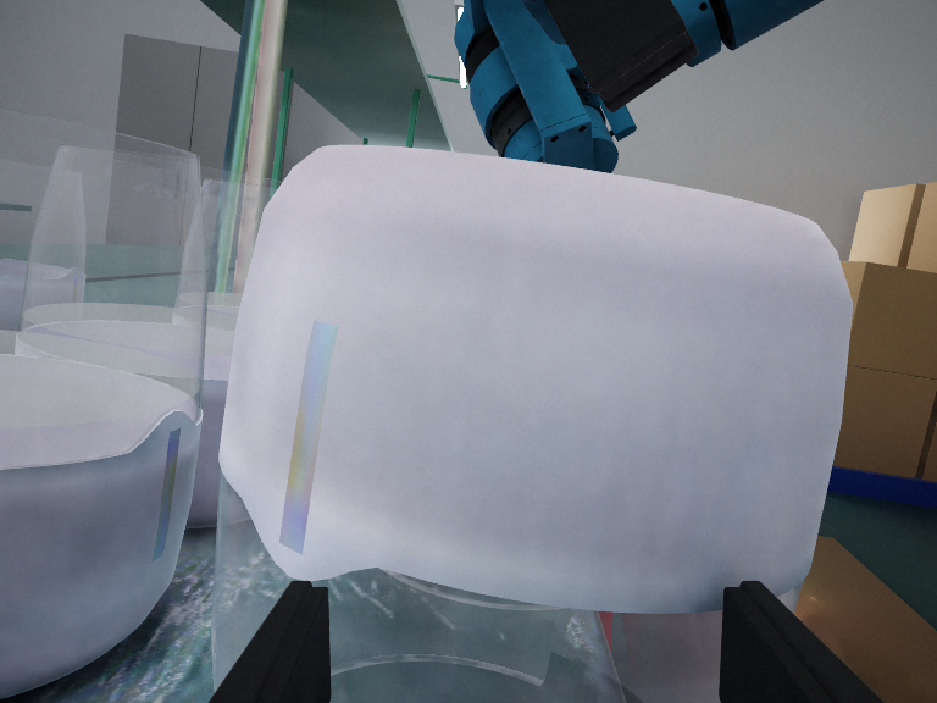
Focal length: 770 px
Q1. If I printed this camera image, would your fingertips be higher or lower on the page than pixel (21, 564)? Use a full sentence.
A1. The fingertips are lower in the camera image.

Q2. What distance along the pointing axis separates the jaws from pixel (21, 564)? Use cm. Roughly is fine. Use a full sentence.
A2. The gripper's remaining advance to be level with pixel (21, 564) is 8 cm.

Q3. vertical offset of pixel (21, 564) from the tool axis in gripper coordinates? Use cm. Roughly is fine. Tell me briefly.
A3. It's 2 cm down.

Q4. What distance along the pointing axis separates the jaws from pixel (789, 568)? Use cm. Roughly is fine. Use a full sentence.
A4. The gripper's remaining advance to be level with pixel (789, 568) is 2 cm.

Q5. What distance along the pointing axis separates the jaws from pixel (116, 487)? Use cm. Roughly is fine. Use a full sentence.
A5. The gripper's remaining advance to be level with pixel (116, 487) is 10 cm.

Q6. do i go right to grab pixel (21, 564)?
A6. no

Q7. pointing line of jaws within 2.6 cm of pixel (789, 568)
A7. no

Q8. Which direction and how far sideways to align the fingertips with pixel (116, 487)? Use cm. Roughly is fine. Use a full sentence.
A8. Taken left-right from the claw, pixel (116, 487) is located 12 cm left.

